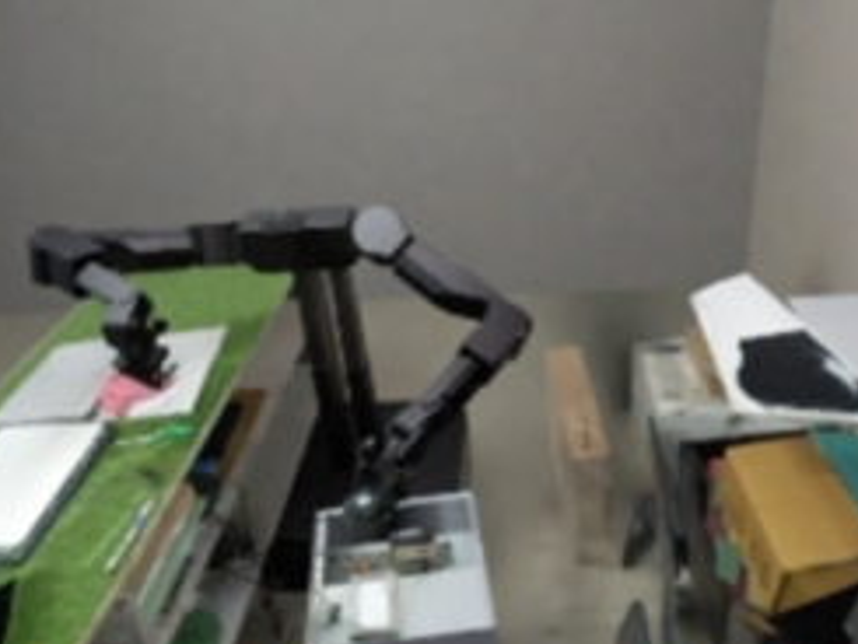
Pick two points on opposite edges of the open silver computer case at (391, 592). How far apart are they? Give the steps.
Real size ≈ 34.6 cm
Edges: (308, 603), (486, 580)
Size in the image = √((486 - 308)² + (603 - 580)²) = 179 px
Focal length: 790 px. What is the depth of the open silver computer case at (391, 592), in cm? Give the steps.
Distance = focal length × real size / size in the image = 790 × 34.6 / 179 = 152.7 cm
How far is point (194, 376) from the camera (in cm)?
185.4
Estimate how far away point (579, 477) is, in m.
2.048
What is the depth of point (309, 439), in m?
2.453
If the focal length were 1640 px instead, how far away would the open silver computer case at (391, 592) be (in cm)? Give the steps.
Distance = focal length × real size / size in the image = 1640 × 34.6 / 179 = 317.0 cm
